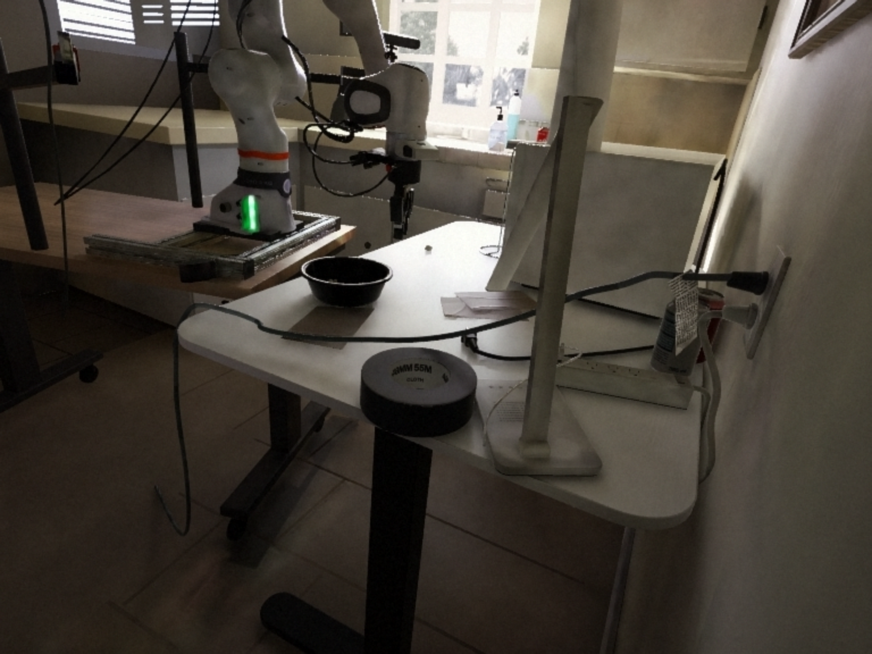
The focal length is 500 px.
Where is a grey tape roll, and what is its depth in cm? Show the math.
Location: (392, 391)
Edges: (360, 392), (475, 392)
Apparent size = 475 − 360 = 115 px
Actual size ≈ 14.4 cm
Distance = focal length × actual size / apparent size = 500 × 14.4 / 115 = 62.6 cm
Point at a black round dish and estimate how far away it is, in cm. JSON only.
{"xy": [349, 275], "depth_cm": 106.9}
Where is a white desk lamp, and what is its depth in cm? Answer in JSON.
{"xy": [528, 424], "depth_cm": 56.9}
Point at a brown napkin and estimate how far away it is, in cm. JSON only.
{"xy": [454, 308], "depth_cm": 99.5}
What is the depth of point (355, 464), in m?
1.67
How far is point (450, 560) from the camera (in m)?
1.35
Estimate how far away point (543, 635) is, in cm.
118.4
